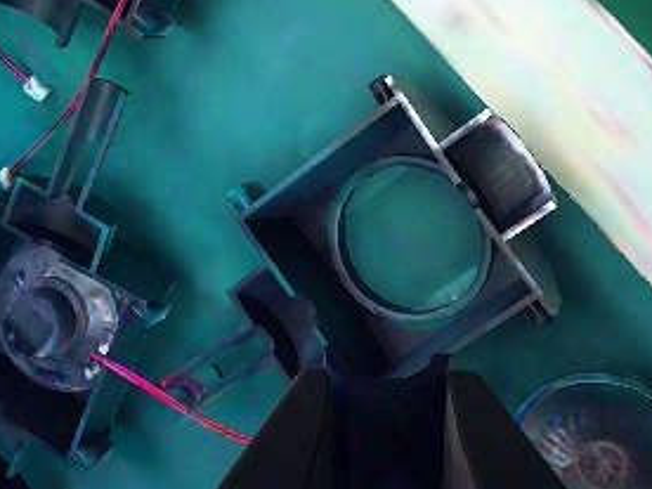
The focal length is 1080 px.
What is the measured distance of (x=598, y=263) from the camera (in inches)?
11.02

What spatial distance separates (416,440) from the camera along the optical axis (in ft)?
0.355

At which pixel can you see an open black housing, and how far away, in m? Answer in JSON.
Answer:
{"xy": [10, 296], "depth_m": 0.327}

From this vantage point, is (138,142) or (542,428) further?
(138,142)

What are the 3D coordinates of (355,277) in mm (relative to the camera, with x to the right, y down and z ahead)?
(8, 9, 299)

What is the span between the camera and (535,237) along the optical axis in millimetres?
284

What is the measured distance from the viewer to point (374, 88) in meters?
0.261

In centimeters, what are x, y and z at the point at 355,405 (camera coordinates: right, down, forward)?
(0.3, 1.6, 10.6)

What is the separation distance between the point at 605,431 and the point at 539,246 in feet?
0.162

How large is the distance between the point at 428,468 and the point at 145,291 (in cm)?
19.6

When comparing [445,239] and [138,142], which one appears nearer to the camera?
[445,239]

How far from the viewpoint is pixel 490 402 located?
0.100 metres

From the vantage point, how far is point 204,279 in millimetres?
319

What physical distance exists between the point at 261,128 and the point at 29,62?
0.079 metres

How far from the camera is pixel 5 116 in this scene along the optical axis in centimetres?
33.3

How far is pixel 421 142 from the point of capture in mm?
287

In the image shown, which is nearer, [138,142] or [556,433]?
[556,433]

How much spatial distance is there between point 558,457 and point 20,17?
0.202m
